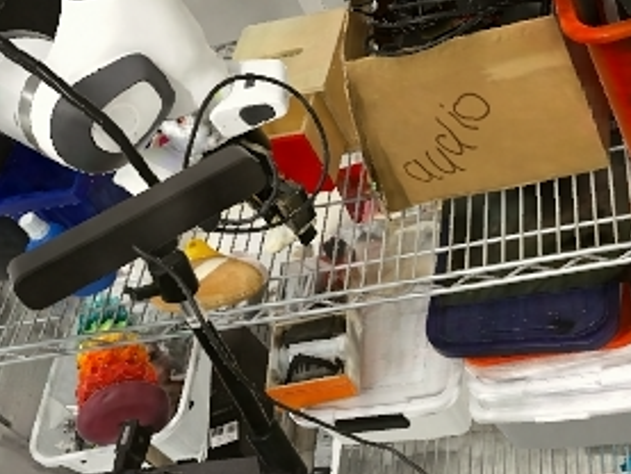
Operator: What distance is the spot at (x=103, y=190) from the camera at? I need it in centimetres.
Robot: 113.2
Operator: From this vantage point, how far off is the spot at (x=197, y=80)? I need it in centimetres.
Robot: 84.7
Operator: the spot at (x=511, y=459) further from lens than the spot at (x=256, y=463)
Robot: yes
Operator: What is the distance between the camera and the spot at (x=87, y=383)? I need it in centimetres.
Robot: 161.0
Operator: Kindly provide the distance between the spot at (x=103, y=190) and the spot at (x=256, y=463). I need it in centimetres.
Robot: 43.7
